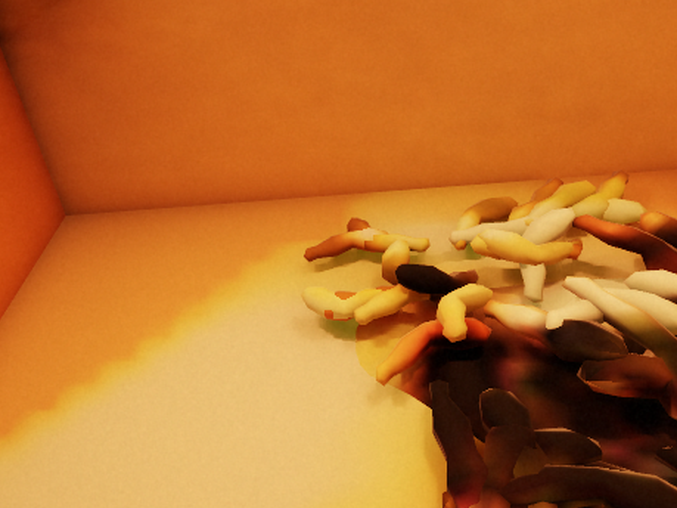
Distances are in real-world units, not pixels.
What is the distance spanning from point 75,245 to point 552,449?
0.925ft

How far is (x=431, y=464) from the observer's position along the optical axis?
24.2 centimetres

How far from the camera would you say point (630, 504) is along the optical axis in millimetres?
212

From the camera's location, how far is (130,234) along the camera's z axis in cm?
37.0

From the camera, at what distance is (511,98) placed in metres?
0.351

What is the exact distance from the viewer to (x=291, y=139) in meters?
0.362

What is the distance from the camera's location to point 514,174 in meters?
0.382

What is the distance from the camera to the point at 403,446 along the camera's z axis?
248mm

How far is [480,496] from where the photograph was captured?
216mm

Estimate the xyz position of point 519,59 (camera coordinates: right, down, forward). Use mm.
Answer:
(90, -104, 337)

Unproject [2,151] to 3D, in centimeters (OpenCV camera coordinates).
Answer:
(-20.0, -6.0, 31.6)

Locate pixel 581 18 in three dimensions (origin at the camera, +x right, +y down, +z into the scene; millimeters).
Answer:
(116, -120, 325)

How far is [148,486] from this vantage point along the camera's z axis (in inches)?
9.23

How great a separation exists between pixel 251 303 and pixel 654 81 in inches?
9.34
